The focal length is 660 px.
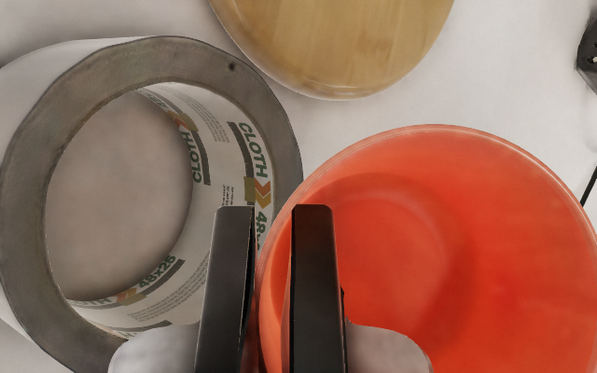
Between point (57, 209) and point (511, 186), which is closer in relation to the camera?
point (511, 186)

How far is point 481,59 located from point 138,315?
24.9cm

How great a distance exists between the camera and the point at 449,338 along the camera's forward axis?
0.468 feet

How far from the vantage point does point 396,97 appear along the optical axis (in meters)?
0.33

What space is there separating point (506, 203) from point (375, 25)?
7.21 inches

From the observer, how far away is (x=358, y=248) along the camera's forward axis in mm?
142

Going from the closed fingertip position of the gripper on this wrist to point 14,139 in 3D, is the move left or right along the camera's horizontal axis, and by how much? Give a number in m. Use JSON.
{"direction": "left", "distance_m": 0.065}

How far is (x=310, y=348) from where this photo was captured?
0.280 feet

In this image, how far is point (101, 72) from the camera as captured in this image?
0.564ft

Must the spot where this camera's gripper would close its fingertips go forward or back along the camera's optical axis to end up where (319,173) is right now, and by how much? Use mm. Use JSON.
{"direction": "back", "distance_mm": 19}

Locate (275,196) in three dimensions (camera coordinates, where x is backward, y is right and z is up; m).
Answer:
(-0.218, -0.007, -0.003)

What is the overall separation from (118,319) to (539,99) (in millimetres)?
314

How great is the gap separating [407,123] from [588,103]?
20.2 centimetres

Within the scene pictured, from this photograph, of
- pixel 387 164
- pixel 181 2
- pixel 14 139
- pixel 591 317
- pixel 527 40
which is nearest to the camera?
pixel 591 317

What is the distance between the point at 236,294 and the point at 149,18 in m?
0.16

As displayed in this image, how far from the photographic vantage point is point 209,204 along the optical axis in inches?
9.63

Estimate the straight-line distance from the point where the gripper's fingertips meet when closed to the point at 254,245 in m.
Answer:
0.02

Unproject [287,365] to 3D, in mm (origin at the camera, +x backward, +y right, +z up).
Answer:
(-90, -1, -24)

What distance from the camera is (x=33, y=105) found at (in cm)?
16.2

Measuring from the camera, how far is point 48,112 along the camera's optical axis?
6.47 inches

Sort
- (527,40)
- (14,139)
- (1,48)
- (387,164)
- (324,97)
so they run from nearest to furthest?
(387,164) < (14,139) < (1,48) < (324,97) < (527,40)

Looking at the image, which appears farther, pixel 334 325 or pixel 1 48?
pixel 1 48

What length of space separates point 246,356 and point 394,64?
0.23 metres

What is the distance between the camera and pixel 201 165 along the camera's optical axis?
247 mm

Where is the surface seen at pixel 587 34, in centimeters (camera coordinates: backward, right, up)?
(-44.7, 19.4, 10.3)

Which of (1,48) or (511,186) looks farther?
(1,48)

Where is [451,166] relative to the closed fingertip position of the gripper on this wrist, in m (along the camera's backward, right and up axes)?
(-0.005, 0.032, 0.015)
